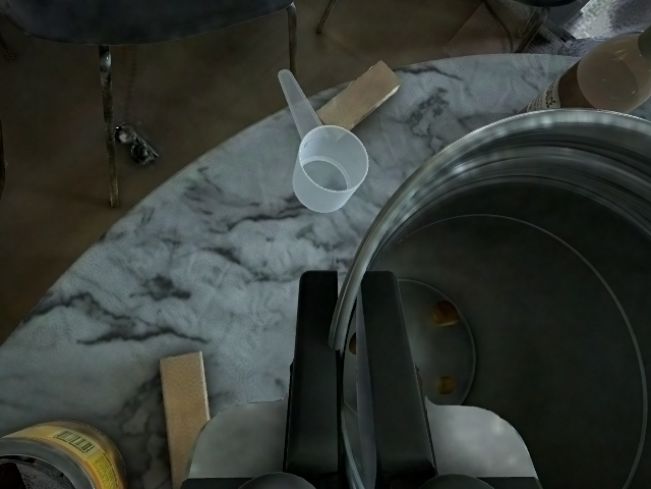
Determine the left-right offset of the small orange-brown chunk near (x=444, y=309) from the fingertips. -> 1.8 in to the right.
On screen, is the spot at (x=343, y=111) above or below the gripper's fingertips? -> Above.
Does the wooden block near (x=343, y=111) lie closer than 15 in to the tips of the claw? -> Yes.
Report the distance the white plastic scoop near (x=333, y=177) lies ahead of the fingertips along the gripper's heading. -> 9.3 in.
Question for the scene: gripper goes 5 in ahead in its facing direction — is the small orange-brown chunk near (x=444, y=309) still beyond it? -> No.
